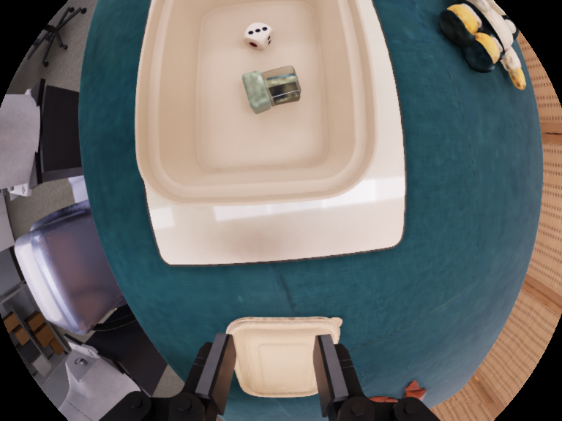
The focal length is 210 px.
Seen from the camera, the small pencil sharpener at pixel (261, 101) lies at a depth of 4 inches.
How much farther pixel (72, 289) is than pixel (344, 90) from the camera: 4 inches.
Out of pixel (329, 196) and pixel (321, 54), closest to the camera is pixel (329, 196).
